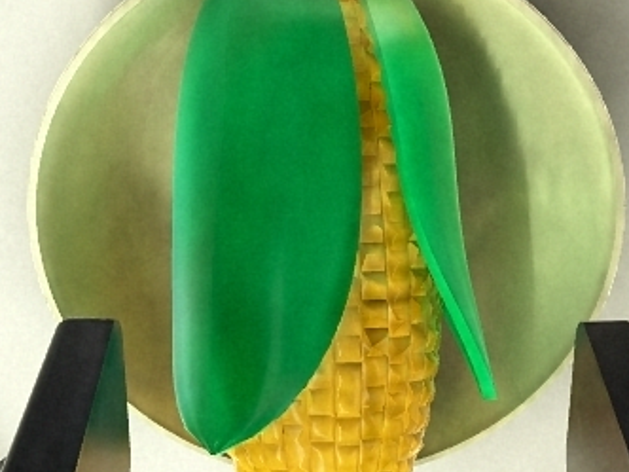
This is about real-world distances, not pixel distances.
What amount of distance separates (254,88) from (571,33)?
0.061 meters

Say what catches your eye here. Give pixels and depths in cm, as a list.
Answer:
- toy corn [321,247]: 17.1 cm

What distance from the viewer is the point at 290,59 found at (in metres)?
0.174

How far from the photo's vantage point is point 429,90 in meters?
0.183

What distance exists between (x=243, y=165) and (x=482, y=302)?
0.056 m

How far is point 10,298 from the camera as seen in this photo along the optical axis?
9.14 inches

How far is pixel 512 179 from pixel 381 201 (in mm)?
40

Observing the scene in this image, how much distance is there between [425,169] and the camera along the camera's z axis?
0.180 m

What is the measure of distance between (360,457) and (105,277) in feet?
0.163

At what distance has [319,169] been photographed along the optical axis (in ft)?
0.565

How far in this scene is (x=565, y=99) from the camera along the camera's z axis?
0.188 meters

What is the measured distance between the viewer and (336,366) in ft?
0.583

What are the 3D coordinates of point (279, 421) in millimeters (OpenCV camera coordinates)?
(-5, 25, 181)

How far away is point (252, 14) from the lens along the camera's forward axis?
0.582ft

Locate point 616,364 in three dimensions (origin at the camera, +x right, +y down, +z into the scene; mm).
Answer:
(32, 14, 141)
